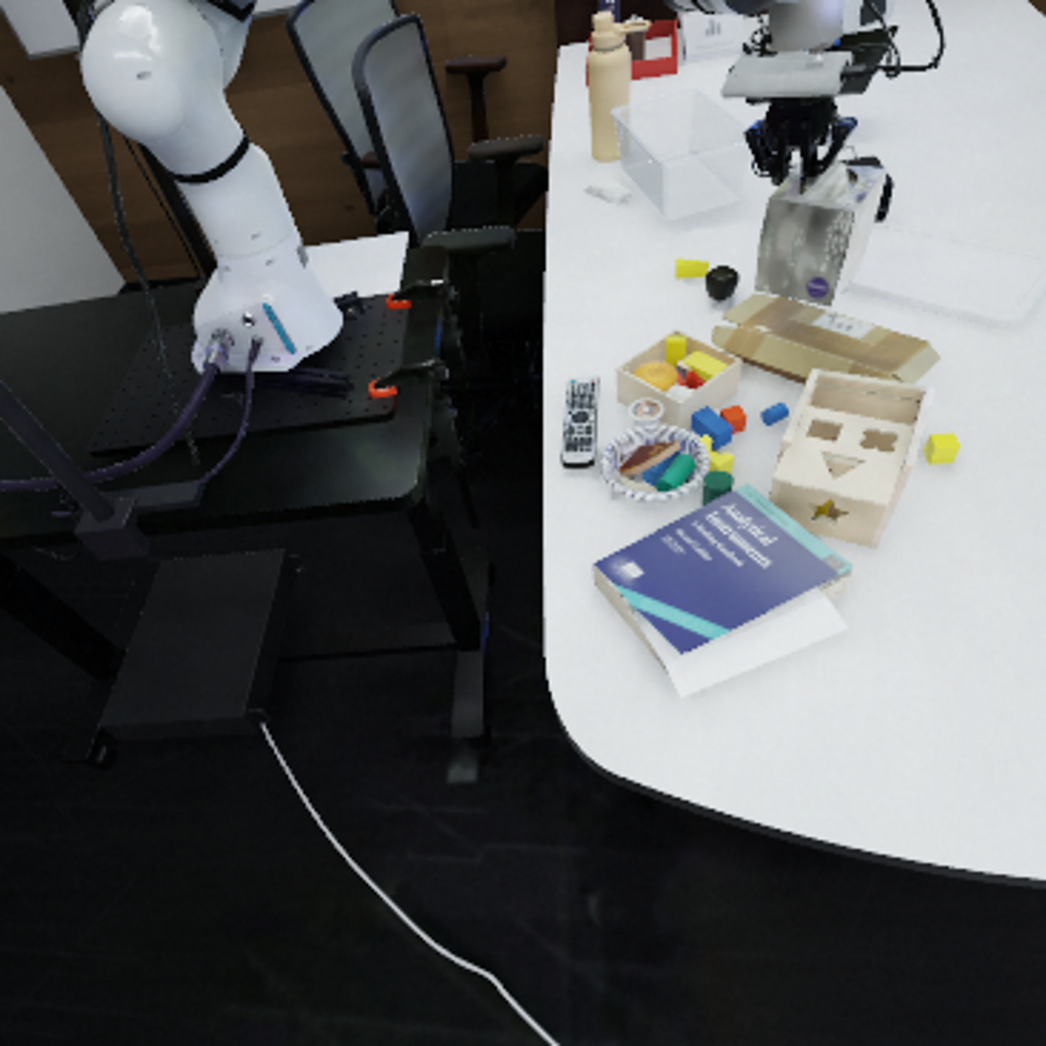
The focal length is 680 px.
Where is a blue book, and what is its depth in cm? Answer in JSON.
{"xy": [775, 555], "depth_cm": 80.2}
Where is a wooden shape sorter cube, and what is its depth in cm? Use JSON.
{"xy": [875, 467], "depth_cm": 75.4}
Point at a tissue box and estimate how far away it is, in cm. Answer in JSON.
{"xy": [844, 207], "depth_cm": 84.5}
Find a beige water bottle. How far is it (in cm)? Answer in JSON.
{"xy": [610, 92], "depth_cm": 148.0}
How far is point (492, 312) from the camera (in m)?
1.763
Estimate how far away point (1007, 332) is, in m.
1.037
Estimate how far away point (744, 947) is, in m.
1.266
